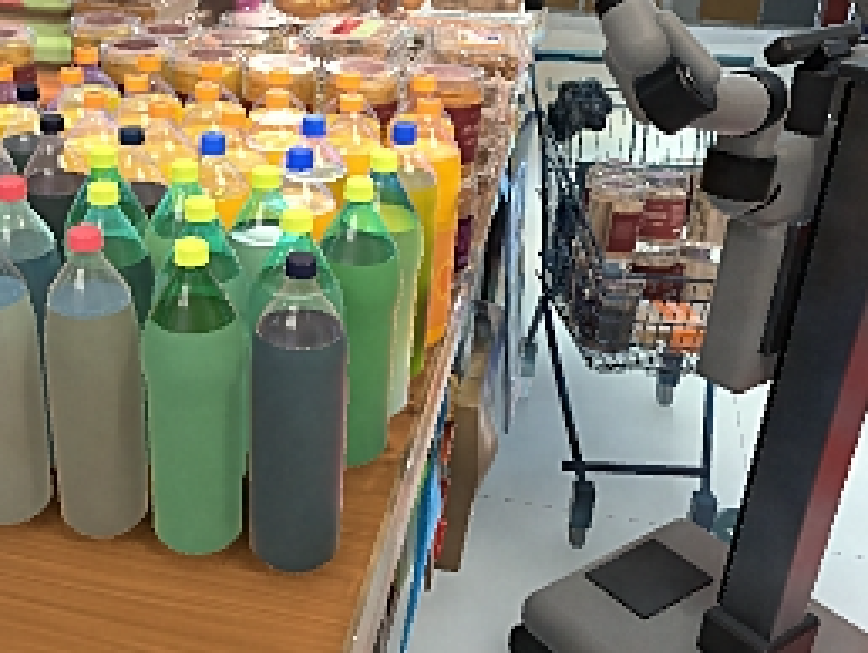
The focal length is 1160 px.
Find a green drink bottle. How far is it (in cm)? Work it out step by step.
Position in the image: (176, 371)
Opposite edges: (148, 395), (242, 395)
Span in pixels = 242 − 148 = 94 px
Actual span ≈ 8.9 cm
Distance from the camera = focal length × actual span ÷ span in pixels = 1160 × 8.9 ÷ 94 = 109.8 cm
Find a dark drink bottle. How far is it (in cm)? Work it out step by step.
Position in the image: (291, 459)
Opposite edges: (249, 412), (345, 412)
Span in pixels = 345 − 249 = 96 px
Actual span ≈ 9.0 cm
Distance from the camera = focal length × actual span ÷ span in pixels = 1160 × 9.0 ÷ 96 = 108.8 cm
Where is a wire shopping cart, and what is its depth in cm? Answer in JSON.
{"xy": [570, 112], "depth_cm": 268.0}
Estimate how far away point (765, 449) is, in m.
1.831
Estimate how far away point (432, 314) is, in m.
1.554
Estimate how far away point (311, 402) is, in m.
1.063
